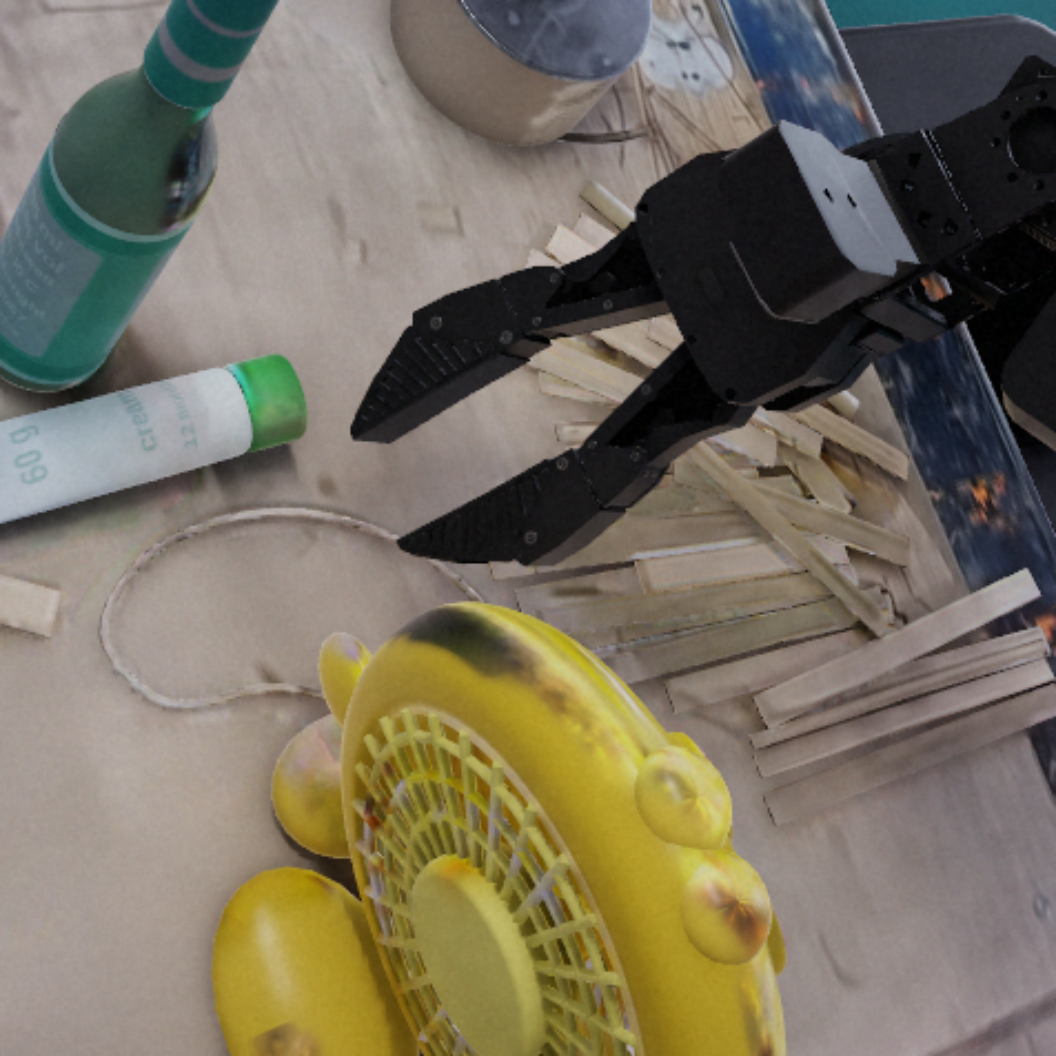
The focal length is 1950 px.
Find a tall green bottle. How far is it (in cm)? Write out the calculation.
Pixel: (118, 187)
Opposite edges: (24, 192), (159, 272)
Size in the image = √((159 − 24)² + (272 − 192)²) = 157 px
Real size ≈ 4.9 cm
Distance = focal length × real size ÷ size in the image = 1950 × 4.9 ÷ 157 = 60.9 cm
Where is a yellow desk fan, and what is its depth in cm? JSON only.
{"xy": [493, 806], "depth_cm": 54.7}
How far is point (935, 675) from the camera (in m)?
0.858
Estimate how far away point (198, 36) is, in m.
0.535
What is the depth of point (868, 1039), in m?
0.777
